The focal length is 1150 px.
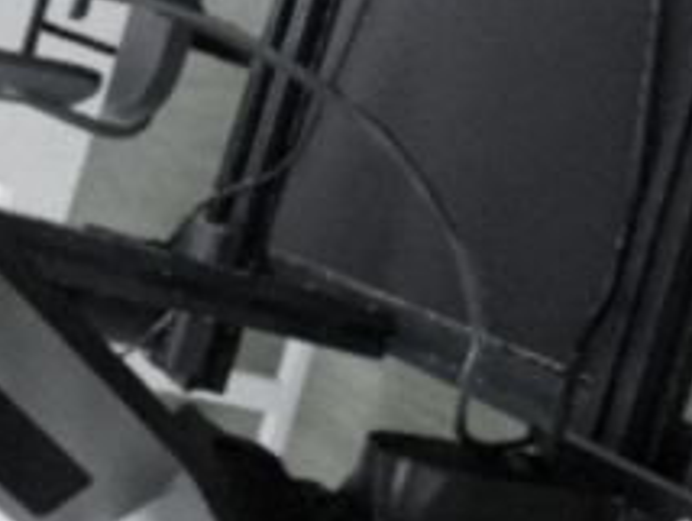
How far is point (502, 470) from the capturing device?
40.8cm

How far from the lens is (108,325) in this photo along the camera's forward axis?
37.24 inches

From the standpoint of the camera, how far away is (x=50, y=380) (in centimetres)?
31.3

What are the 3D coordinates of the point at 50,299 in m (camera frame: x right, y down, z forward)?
(-0.080, 0.010, 0.325)

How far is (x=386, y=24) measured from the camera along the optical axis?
33.81 inches

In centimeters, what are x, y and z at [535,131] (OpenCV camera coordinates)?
(10.6, -7.2, 63.4)

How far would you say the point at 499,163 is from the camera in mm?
659

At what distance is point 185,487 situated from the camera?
13.42 inches

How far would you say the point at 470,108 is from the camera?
2.322 feet

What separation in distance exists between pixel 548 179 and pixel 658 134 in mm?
86

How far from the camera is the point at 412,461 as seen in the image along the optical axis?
0.39m

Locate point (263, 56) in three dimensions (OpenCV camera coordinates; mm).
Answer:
(-22, -55, 314)

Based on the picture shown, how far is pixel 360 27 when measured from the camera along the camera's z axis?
2.961ft
